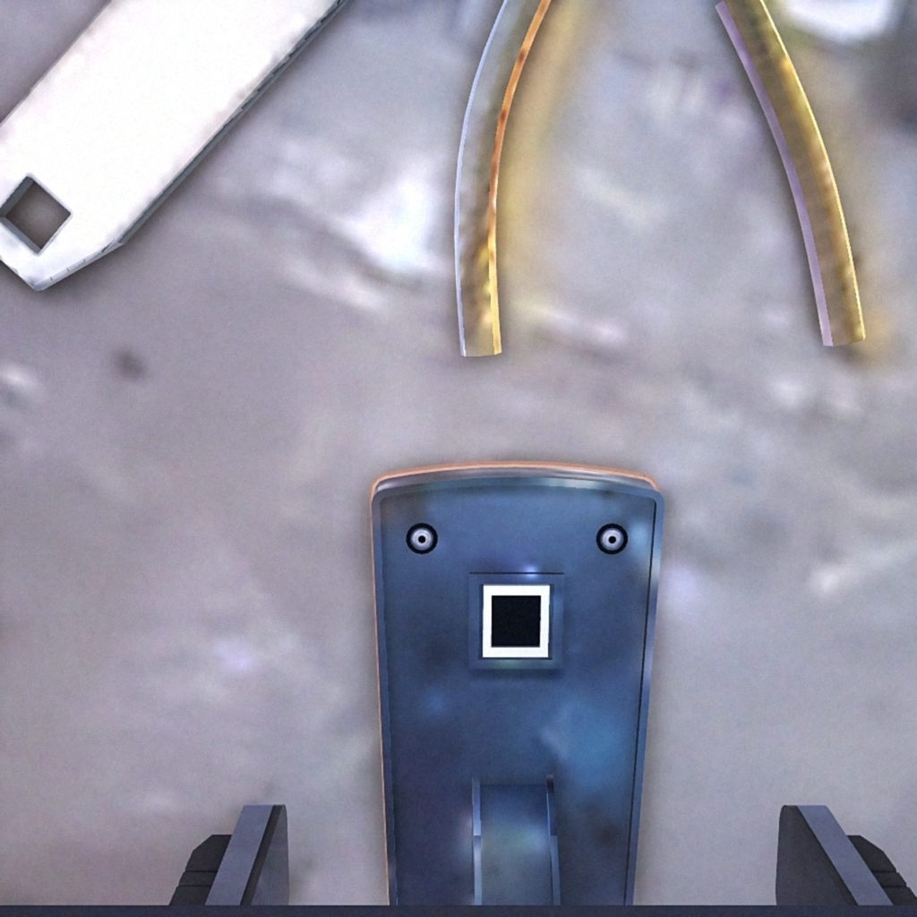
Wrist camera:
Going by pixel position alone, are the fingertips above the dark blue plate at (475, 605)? No.
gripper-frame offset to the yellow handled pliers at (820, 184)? The TCP reaches the yellow handled pliers at (820, 184) after a tool-frame translation of 2.2 in to the right, 4.6 in up and 1.3 in forward.
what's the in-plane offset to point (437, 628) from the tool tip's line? 0.7 in to the left and 1.1 in up, roughly.
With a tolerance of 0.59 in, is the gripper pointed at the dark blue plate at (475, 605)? No.
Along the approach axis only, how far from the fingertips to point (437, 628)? 1.2 in more.
